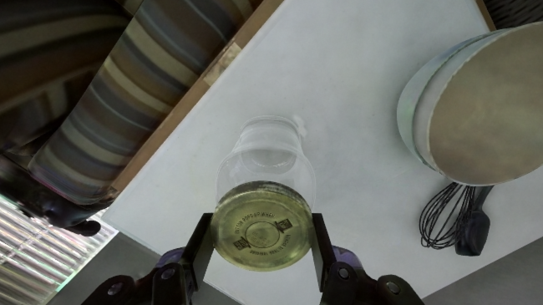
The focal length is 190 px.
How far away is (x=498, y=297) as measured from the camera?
45.9cm

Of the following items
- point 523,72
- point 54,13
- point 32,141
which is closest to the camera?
point 523,72

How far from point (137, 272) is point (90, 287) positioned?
0.405 ft

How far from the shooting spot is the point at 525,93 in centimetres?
20.1

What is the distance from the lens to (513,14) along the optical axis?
0.898 ft

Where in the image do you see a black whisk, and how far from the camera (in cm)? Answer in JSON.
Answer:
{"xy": [454, 184], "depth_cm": 28.5}

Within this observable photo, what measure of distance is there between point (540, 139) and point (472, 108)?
0.07m

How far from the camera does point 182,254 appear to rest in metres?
0.10

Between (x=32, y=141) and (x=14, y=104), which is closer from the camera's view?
(x=14, y=104)

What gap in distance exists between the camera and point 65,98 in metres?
0.33

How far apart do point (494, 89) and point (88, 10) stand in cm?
63.3

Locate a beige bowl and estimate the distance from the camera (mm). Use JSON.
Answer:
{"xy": [510, 130], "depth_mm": 213}

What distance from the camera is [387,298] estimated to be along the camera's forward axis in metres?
0.07

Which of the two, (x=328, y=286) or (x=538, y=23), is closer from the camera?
(x=328, y=286)

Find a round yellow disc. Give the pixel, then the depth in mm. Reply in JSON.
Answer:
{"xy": [273, 231], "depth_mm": 119}

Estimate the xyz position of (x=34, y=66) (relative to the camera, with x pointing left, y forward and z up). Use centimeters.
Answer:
(34.3, 29.7, 12.5)

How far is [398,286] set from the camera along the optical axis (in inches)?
3.04

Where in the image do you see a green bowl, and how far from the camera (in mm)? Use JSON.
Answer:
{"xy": [422, 77], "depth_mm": 192}

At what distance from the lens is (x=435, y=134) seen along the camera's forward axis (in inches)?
9.69

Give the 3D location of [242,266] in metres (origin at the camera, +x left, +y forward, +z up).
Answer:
(0.018, 0.130, -0.076)

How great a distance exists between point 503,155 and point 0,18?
672 millimetres
